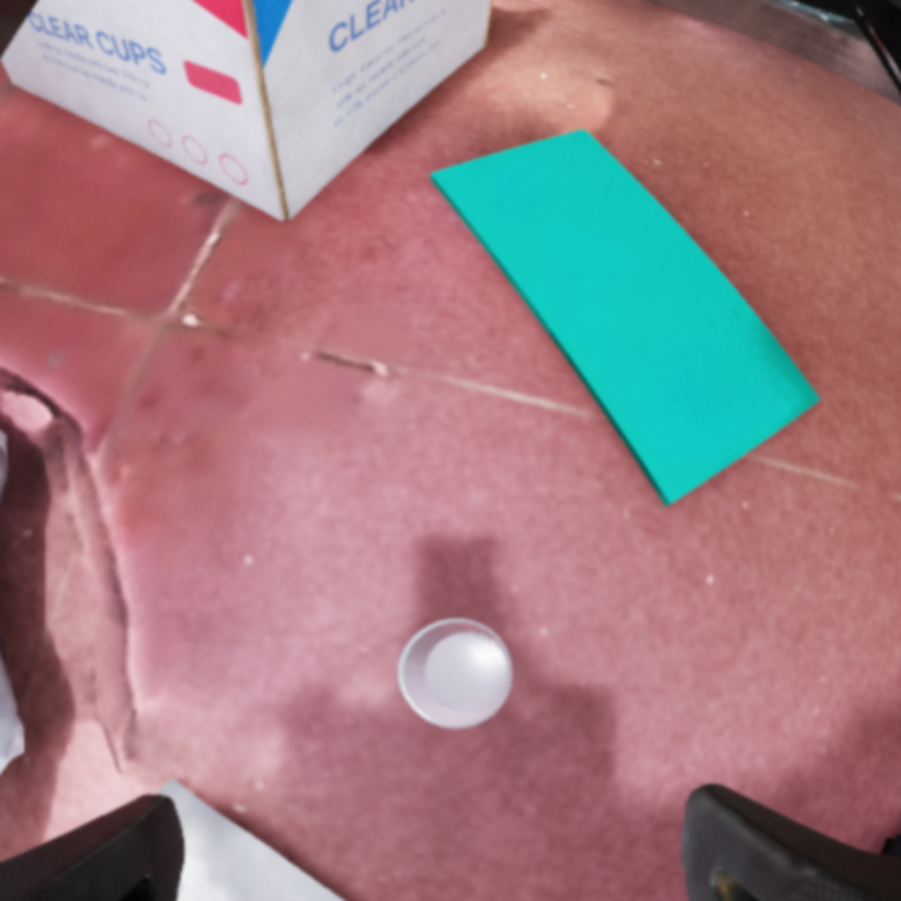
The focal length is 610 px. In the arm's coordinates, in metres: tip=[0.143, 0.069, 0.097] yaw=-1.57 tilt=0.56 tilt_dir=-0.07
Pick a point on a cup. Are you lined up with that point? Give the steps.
Cup: pixel (443, 659)
Spot straight below the gripper: (407, 736)
Offset right in the picture ≈ 0.009 m
Offset up in the picture ≈ 0.032 m
Picture right, in the arm's axes = (cos(yaw), sin(yaw)) = (cos(-1.57), sin(-1.57)) = (0.001, -1.000)
Picture up, in the arm's axes = (-sin(yaw), cos(yaw)) = (1.000, 0.001)
Move = offset right * picture right + offset up * picture up = 0.009 * (0.001, -1.000) + 0.032 * (1.000, 0.001) = (0.032, -0.009) m
Goal = tip + move = (0.143, 0.069) + (0.032, -0.009) = (0.175, 0.060) m
Length of the move = sqrt(0.032^2 + (-0.009)^2) = 0.033 m
Lined up (within 0.02 m)? 0.033 >= 0.02, so no
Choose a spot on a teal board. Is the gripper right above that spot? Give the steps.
Teal board: pixel (564, 213)
Spot straight below the gripper: (407, 736)
Offset right in the picture ≈ 0.093 m
Offset up in the picture ≈ 0.281 m
Picture right, in the arm's axes = (cos(yaw), sin(yaw)) = (cos(-1.57), sin(-1.57)) = (0.001, -1.000)
Picture up, in the arm's axes = (-sin(yaw), cos(yaw)) = (1.000, 0.001)
Move = offset right * picture right + offset up * picture up = 0.093 * (0.001, -1.000) + 0.281 * (1.000, 0.001) = (0.281, -0.093) m
Goal = tip + move = (0.143, 0.069) + (0.281, -0.093) = (0.424, -0.024) m
Length of the move = sqrt(0.281^2 + (-0.093)^2) = 0.296 m
Lined up (within 0.02 m)? 0.296 >= 0.02, so no
